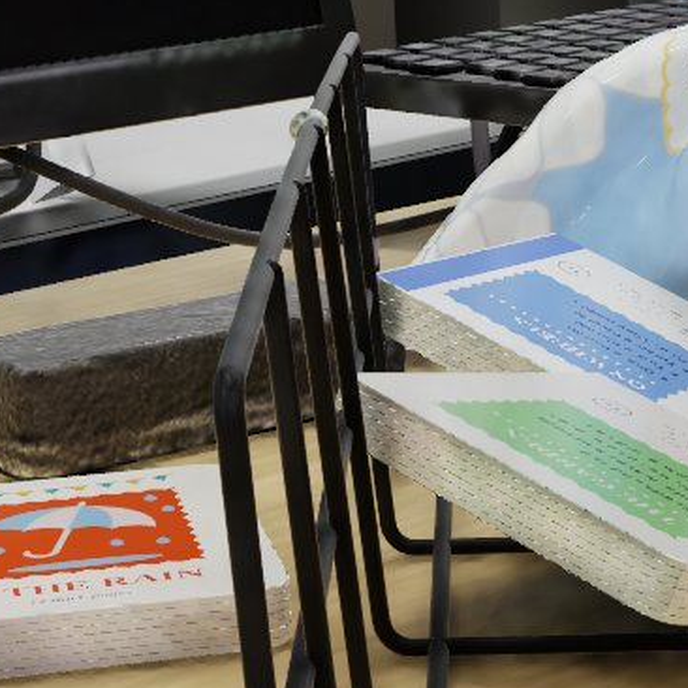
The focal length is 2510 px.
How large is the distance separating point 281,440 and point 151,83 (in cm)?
45.8

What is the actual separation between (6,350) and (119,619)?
0.172m

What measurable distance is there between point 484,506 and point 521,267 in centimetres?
19.4

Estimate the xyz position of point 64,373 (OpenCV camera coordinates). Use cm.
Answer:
(-7.2, 0.8, 65.0)

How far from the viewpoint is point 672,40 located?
72.6 cm

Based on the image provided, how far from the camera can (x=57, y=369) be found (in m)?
0.649

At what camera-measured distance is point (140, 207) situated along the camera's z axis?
818 millimetres

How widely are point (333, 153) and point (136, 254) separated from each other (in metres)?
0.754

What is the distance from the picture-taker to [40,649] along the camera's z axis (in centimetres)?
51.1

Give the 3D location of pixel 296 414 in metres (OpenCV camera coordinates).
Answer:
(-0.007, 0.010, 0.361)

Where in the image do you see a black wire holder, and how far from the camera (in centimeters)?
(335, 536), 43.1 centimeters

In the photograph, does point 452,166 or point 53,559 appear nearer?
point 53,559

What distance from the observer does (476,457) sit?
0.493 m

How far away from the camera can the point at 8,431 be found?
65.5 centimetres

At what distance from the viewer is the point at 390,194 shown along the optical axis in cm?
143.6

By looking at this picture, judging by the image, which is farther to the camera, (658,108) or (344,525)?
(658,108)

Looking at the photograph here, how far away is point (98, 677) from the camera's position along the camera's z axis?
1.676 feet
